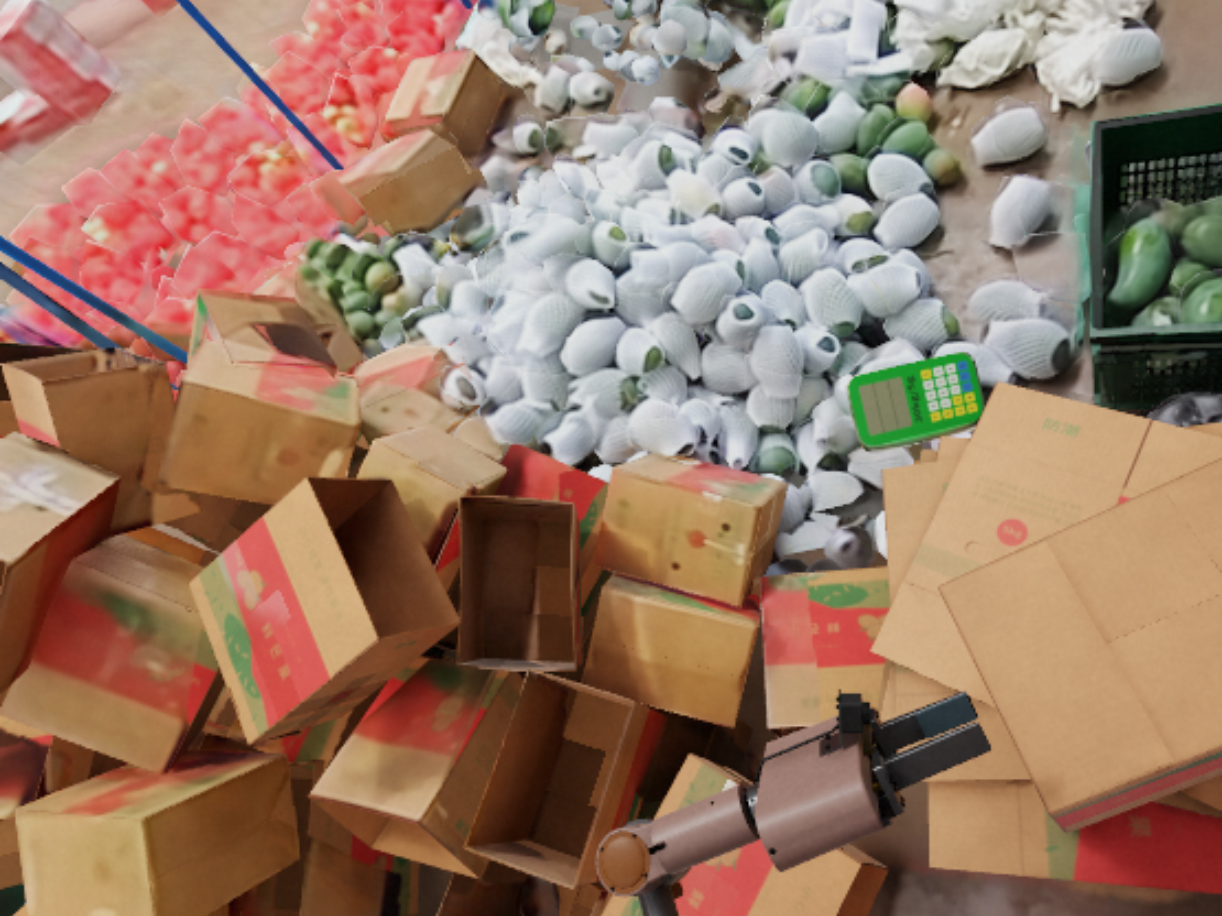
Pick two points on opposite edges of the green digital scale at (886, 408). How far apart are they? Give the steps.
Physical span ≈ 24.3 cm
Edge pixels: (854, 424), (984, 395)
Span in the image = sqrt((984 - 854)^2 + (424 - 395)^2) = 133 px
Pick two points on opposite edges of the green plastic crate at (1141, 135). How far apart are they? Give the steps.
Physical span ≈ 56.6 cm
Edge pixels: (1175, 110), (1209, 384)
Span in the image = sqrt((1209 - 1175)^2 + (384 - 110)^2) = 276 px
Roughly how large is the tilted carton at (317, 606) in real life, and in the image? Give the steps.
Physical span ≈ 35.8 cm
Edge pixels: (269, 509), (363, 699)
Span in the image = sqrt((363 - 269)^2 + (699 - 509)^2) = 212 px
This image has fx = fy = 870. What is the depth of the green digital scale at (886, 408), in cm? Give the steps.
Depth = focal length * physical span / span in the image = 870 * 24.3 / 133 = 159.0 cm
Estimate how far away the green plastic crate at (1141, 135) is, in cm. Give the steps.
Depth = focal length * physical span / span in the image = 870 * 56.6 / 276 = 178.4 cm
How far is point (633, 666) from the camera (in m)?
1.615
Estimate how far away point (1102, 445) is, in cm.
107.1
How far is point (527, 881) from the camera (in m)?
1.808
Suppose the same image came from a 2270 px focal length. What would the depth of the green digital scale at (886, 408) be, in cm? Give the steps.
Depth = focal length * physical span / span in the image = 2270 * 24.3 / 133 = 414.7 cm
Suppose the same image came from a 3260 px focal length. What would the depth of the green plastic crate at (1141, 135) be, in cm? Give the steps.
Depth = focal length * physical span / span in the image = 3260 * 56.6 / 276 = 668.5 cm
